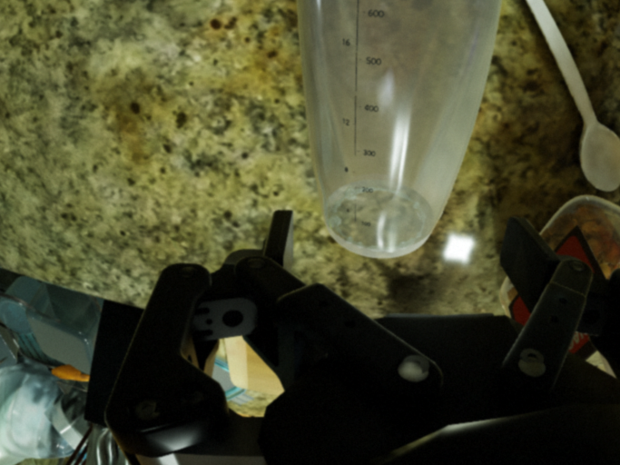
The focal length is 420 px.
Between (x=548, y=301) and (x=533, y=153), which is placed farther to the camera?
(x=533, y=153)

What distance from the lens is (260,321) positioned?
12.0 centimetres

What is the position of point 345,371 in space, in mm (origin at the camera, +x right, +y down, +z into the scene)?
(7, 29, 84)

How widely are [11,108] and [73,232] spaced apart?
5.26 inches

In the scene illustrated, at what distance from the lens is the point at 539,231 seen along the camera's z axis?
294 millimetres

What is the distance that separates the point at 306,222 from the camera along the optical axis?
1.039ft

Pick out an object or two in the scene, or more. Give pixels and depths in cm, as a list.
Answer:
- white spoon (604, 165): 24.4 cm
- clear cup (429, 9): 12.8 cm

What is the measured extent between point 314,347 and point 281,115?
191 mm

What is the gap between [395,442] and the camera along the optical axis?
67 millimetres

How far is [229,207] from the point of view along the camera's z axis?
0.32 m

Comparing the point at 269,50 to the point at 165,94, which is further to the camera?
the point at 165,94

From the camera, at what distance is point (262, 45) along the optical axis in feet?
0.77

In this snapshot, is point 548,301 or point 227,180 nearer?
point 548,301

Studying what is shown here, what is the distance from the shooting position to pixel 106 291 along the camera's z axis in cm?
41.3

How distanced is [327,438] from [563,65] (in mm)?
242

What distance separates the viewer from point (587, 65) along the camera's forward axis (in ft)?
0.68

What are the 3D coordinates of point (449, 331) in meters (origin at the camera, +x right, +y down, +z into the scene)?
(0.033, 0.024, 0.094)

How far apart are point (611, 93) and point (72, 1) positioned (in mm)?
368
